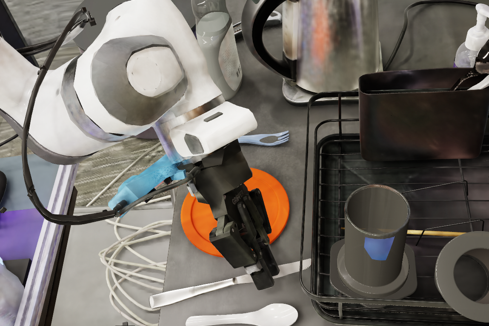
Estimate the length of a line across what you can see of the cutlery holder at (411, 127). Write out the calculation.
Actual size ≈ 11.8 cm
Edges: (422, 68), (425, 159)
Size in the image = √((425 - 422)² + (159 - 68)²) = 91 px
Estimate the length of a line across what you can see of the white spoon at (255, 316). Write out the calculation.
Actual size ≈ 13.4 cm
Edges: (191, 316), (297, 316)
Size in the image = 297 - 191 = 106 px
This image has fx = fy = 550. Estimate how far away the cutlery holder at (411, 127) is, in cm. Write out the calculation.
Depth = focal length × actual size / size in the image = 550 × 11.8 / 91 = 71.3 cm
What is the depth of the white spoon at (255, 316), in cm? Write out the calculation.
Depth = focal length × actual size / size in the image = 550 × 13.4 / 106 = 69.5 cm
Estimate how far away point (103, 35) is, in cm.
54.9
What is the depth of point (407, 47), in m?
0.965
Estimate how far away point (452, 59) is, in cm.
92.7
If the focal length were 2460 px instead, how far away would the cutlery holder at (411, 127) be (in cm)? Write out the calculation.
Depth = focal length × actual size / size in the image = 2460 × 11.8 / 91 = 319.0 cm
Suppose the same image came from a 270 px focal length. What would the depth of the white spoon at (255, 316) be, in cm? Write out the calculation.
Depth = focal length × actual size / size in the image = 270 × 13.4 / 106 = 34.1 cm
